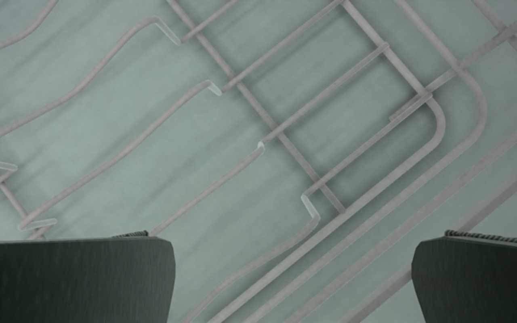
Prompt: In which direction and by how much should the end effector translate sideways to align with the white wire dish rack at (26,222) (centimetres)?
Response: Left: 8.4 cm

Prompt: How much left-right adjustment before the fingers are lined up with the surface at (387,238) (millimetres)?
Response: Right: 35 mm

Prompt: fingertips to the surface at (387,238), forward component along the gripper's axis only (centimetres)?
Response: 4.4 cm

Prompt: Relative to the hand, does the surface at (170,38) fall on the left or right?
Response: Left

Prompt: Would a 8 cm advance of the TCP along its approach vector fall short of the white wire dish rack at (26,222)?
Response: No

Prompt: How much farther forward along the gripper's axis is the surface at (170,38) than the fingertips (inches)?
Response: 5.2 in

